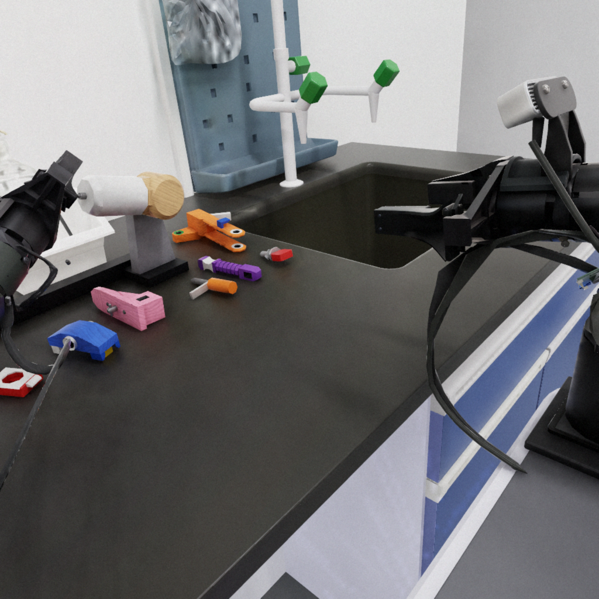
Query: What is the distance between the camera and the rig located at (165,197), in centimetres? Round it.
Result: Around 66 cm.
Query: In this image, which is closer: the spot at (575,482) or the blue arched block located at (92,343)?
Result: The spot at (575,482) is closest.
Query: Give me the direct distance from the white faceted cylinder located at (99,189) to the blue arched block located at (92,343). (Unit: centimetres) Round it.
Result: Roughly 18 cm.
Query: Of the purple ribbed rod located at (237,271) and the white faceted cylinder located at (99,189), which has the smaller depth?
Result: The white faceted cylinder sits closer.
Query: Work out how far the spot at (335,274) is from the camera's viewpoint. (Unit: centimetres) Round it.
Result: 72 cm or so.
